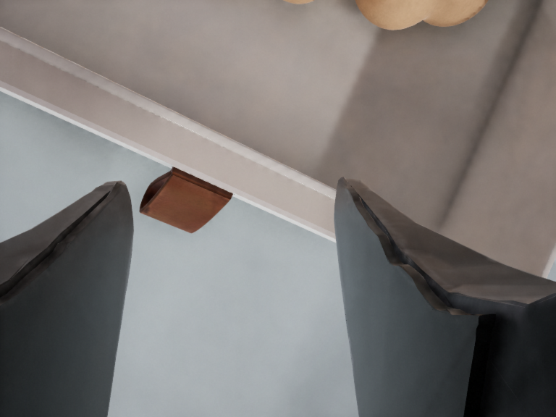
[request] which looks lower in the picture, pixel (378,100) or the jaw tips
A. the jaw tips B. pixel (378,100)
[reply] A.
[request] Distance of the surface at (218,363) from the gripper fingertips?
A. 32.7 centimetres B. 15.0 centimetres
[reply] B.
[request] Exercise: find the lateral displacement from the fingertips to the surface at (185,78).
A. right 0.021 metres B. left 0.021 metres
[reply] B.
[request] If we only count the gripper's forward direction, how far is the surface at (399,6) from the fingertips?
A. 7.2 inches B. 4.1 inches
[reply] B.
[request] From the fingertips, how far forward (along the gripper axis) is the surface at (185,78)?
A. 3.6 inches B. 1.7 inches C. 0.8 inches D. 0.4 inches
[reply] A.
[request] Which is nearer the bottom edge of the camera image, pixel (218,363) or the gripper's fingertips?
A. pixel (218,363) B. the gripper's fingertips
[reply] A.
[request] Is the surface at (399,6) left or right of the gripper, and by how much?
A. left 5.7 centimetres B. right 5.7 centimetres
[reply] B.
